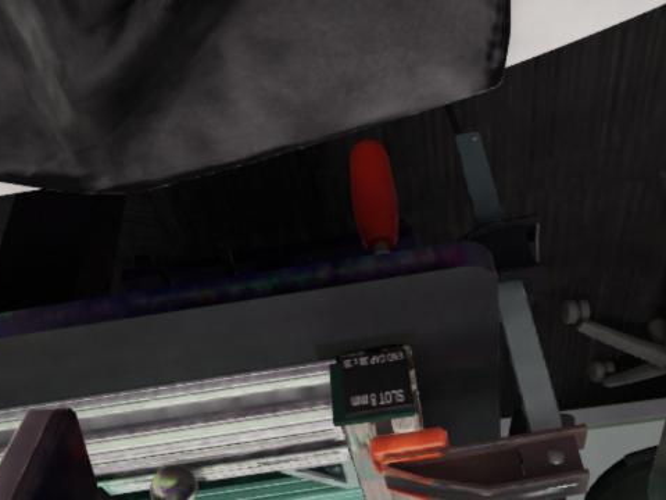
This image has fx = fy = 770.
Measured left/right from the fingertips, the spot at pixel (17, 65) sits 16 centimetres left.
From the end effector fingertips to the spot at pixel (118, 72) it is 27 centimetres.
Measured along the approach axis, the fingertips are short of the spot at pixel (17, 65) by 24 centimetres.
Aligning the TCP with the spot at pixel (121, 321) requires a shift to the left.
